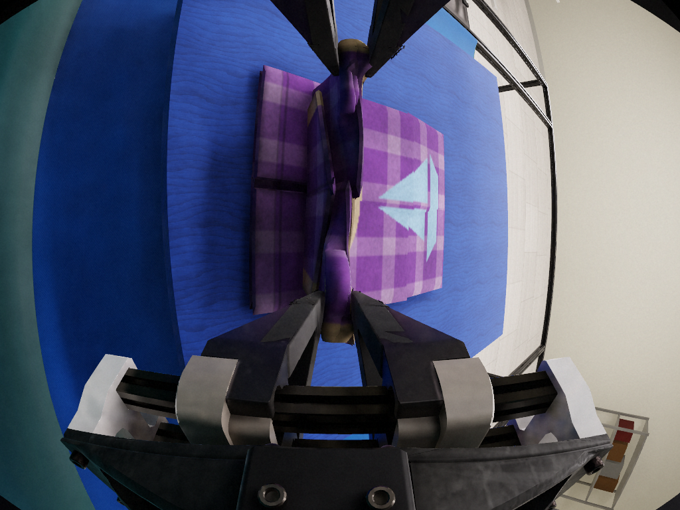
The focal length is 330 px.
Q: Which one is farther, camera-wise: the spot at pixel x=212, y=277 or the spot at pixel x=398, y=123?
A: the spot at pixel x=398, y=123
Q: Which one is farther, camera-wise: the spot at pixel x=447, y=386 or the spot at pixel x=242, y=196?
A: the spot at pixel x=242, y=196
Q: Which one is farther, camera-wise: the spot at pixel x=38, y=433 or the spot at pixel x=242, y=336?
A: the spot at pixel x=38, y=433
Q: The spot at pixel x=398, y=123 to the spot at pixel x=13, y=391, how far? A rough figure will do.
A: ~15 inches
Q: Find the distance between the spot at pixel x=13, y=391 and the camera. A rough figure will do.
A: ~6 inches
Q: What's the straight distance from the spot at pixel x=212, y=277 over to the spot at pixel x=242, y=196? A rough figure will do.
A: ~2 inches
